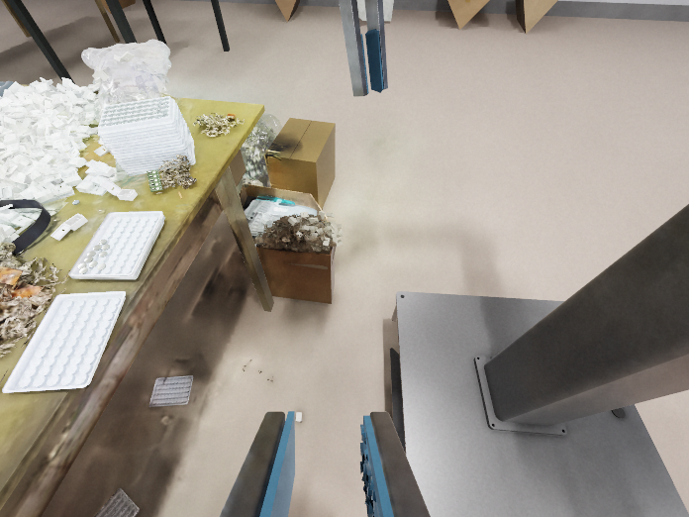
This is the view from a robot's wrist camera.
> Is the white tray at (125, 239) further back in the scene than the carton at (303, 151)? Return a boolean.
False
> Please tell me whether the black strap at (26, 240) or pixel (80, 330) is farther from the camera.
Probably the black strap at (26, 240).
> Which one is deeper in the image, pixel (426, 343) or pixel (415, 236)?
I'd go with pixel (415, 236).
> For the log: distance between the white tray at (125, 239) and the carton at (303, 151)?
Roughly 993 mm in a straight line.
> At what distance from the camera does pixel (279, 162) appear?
About 1309 mm.
